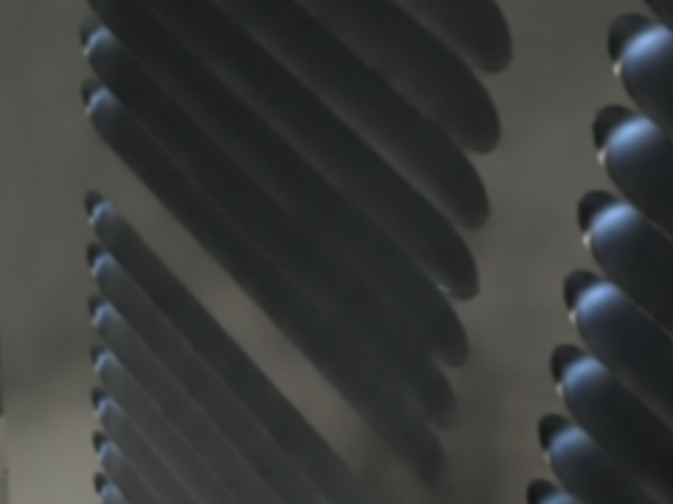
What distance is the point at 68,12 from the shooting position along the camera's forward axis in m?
0.336

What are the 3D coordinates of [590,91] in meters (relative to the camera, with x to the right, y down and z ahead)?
(0.026, -0.017, 0.229)

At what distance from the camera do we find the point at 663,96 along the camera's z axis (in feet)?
0.728

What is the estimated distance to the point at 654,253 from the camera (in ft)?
0.771

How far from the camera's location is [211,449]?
354 mm

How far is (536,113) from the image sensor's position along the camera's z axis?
239 millimetres

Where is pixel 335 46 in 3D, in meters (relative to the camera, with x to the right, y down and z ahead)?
(0.000, -0.026, 0.278)

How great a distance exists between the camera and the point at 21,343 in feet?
1.350

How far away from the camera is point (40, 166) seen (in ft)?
1.213

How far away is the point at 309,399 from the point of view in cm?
31.2

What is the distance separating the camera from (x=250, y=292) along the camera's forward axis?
0.317 metres

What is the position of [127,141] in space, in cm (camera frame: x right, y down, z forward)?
(-3.3, -1.7, 33.9)
